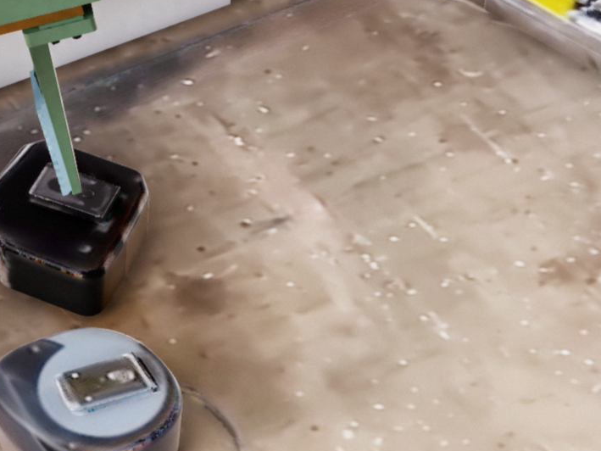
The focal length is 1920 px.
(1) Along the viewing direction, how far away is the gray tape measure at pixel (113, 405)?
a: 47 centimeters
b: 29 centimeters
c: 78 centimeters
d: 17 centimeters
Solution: c
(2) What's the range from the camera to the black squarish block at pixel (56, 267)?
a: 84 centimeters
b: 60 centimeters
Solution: a
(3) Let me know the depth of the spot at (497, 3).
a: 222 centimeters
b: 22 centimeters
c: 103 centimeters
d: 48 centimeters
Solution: c
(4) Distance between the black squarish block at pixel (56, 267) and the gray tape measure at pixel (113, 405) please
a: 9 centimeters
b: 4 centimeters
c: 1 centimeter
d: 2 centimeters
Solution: a
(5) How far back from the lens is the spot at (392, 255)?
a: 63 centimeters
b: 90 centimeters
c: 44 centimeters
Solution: b
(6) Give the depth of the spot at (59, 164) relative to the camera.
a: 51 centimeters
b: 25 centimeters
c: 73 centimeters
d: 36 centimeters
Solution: c
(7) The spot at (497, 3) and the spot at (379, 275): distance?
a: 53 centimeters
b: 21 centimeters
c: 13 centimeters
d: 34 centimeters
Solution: b
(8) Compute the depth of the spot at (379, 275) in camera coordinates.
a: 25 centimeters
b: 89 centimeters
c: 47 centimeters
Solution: b
